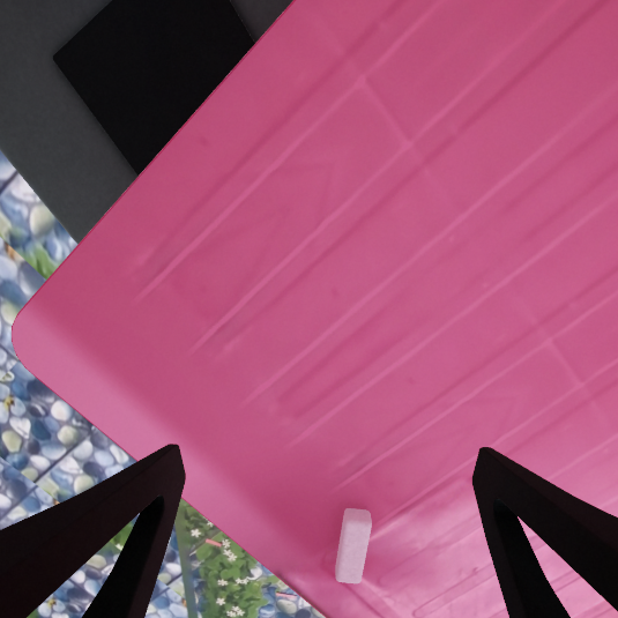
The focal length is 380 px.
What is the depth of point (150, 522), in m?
0.099
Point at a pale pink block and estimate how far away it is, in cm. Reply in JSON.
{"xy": [348, 551], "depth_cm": 23.5}
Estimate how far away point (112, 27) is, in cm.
41.1
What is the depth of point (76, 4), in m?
0.410
